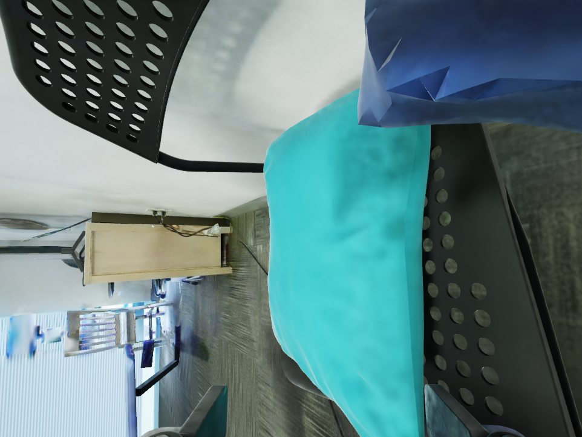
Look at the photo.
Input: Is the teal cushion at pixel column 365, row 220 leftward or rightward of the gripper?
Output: right
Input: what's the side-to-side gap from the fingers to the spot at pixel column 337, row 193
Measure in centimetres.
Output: right: 1.5 centimetres
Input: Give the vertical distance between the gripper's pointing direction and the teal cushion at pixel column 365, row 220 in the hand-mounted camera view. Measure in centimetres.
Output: up: 9.4 centimetres
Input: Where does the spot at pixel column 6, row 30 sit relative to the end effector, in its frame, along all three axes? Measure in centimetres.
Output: left: 28.4 centimetres, up: 27.3 centimetres and forward: 10.1 centimetres
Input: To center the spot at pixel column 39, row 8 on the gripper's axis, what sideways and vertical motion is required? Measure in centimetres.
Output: left: 22.9 centimetres and up: 27.0 centimetres
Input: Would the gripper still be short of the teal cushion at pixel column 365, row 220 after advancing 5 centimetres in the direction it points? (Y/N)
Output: Y
